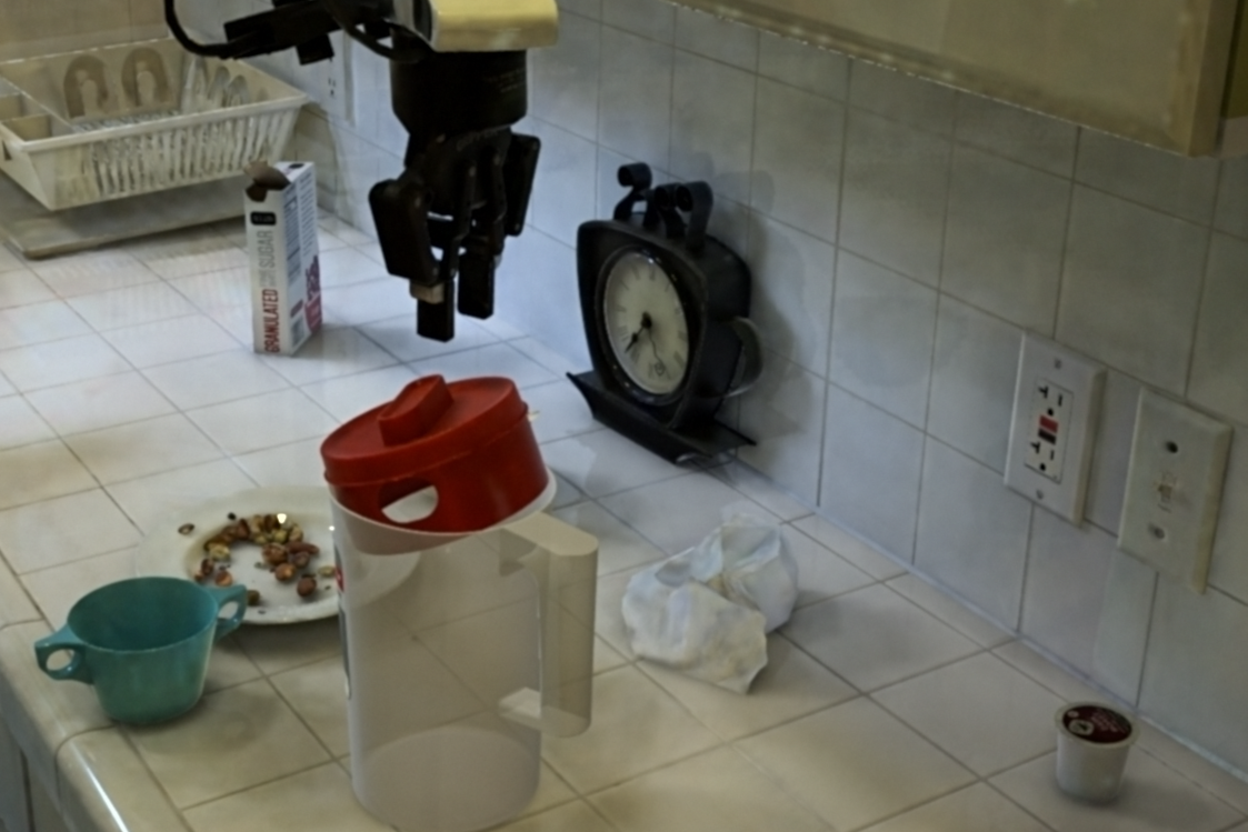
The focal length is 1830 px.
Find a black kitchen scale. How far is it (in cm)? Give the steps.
Location: (661, 401)
Edges: (658, 456), (679, 182)
Size in pixels = √((679 - 658)² + (456 - 182)²) = 275 px
Physical size ≈ 23.8 cm
Depth = focal length × physical size / size in pixels = 1830 × 23.8 / 275 = 158.4 cm
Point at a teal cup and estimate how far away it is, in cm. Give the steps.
Location: (165, 644)
Edges: (98, 704), (168, 576)
Size in pixels = √((168 - 98)² + (704 - 576)²) = 146 px
Physical size ≈ 9.7 cm
Depth = focal length × physical size / size in pixels = 1830 × 9.7 / 146 = 121.6 cm
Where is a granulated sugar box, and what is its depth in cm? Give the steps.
Location: (292, 273)
Edges: (278, 162), (288, 356)
Size in pixels = √((288 - 278)² + (356 - 162)²) = 194 px
Physical size ≈ 18.9 cm
Depth = focal length × physical size / size in pixels = 1830 × 18.9 / 194 = 178.3 cm
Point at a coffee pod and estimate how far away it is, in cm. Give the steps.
Location: (1087, 735)
Edges: (1097, 702), (1097, 802)
Size in pixels = 802 - 702 = 100 px
Physical size ≈ 6.1 cm
Depth = focal length × physical size / size in pixels = 1830 × 6.1 / 100 = 111.6 cm
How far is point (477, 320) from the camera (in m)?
1.861
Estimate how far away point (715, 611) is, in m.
1.246
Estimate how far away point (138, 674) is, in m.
1.159
